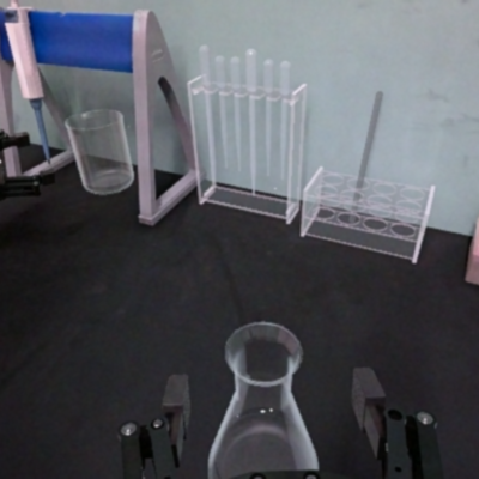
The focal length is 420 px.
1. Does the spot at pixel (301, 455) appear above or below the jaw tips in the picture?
below
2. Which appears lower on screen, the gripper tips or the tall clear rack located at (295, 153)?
the gripper tips
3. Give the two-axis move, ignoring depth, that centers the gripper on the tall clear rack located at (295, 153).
2.6 in to the right / 1.0 in up
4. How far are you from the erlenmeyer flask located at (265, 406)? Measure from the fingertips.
3.2 in
